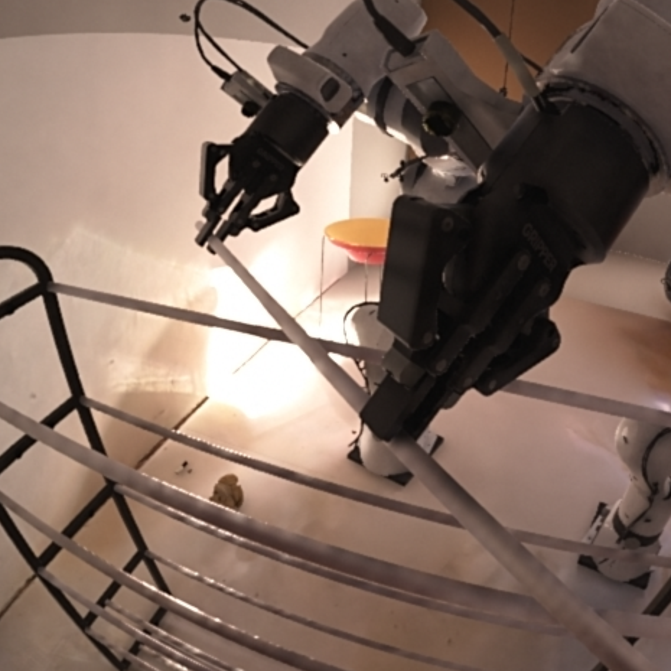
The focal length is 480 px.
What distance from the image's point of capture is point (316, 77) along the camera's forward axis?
1.298 ft

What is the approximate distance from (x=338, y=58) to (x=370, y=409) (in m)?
0.377

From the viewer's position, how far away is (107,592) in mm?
640

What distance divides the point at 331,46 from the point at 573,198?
1.210ft

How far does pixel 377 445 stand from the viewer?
3.629ft

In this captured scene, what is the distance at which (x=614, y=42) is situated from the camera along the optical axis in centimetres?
13.6

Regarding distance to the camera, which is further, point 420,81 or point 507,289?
point 420,81

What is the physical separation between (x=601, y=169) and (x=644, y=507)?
2.667ft

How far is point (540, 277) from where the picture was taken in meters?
0.210

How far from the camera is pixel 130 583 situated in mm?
342

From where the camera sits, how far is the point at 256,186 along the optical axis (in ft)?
1.602

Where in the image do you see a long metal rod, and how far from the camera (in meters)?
[410,452], 0.207 meters

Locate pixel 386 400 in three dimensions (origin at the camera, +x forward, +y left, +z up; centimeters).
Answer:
(22.1, -2.3, -3.0)

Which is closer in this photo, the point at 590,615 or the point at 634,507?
the point at 590,615

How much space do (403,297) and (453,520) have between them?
28.8cm

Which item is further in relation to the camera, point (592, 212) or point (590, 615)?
point (592, 212)

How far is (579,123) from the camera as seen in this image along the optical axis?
17.7cm

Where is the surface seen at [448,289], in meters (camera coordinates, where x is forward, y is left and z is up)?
(0.213, -0.050, 0.021)
